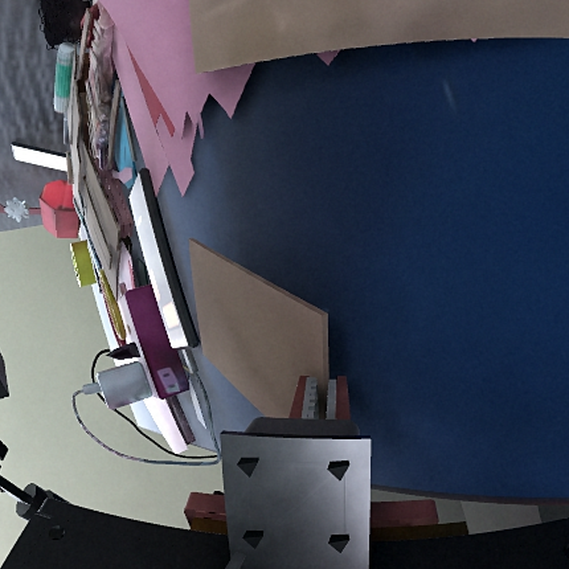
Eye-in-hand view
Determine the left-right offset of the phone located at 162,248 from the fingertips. 14.5 centimeters left
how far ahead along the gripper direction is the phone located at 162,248 18.4 centimeters
